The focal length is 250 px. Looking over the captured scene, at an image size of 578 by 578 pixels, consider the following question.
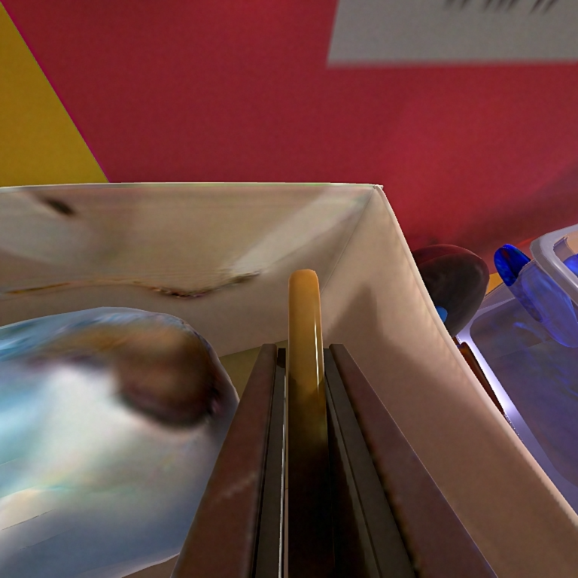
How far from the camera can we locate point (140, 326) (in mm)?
95

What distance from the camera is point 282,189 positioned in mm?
86

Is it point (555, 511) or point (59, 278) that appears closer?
point (555, 511)

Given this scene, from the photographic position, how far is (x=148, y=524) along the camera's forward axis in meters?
0.068

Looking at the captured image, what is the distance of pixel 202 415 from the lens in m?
0.085

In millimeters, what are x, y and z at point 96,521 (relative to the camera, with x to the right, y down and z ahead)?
(-49, 59, 65)

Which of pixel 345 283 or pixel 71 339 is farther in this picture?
pixel 345 283

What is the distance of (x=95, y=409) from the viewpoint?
0.074m

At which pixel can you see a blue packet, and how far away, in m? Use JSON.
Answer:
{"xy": [509, 258], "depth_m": 0.219}

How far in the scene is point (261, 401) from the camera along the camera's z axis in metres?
0.043

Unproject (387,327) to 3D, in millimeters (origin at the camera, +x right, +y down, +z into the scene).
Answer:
(36, 14, 91)

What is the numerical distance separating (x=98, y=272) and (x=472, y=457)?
0.142m

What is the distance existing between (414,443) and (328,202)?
91 millimetres

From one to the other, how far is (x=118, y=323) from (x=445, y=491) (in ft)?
0.399

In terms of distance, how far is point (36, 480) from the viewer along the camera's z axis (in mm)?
63

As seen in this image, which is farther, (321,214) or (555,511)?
(321,214)

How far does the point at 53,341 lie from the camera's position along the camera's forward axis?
8.3cm

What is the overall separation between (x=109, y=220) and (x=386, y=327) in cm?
10.3
